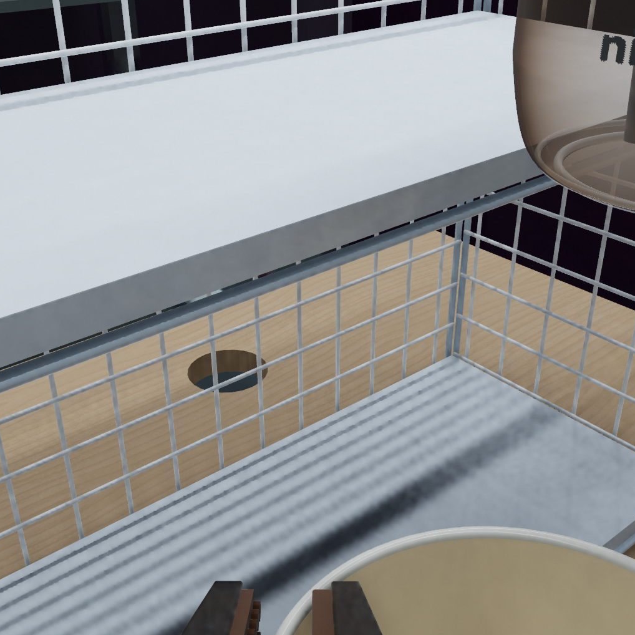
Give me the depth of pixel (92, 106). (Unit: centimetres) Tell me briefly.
The distance between the lens and pixel (92, 106) is 26.6 cm.
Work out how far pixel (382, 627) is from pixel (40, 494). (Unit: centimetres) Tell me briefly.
A straight line from pixel (382, 627) to pixel (40, 494) would be 29.9 cm long.
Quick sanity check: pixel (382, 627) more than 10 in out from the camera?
No
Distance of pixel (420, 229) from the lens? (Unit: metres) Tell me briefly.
In camera coordinates, pixel (420, 229) has a depth of 0.215 m.
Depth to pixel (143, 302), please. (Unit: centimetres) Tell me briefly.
The z-distance from the camera to pixel (143, 302) is 16.6 cm.
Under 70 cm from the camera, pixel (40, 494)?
Yes
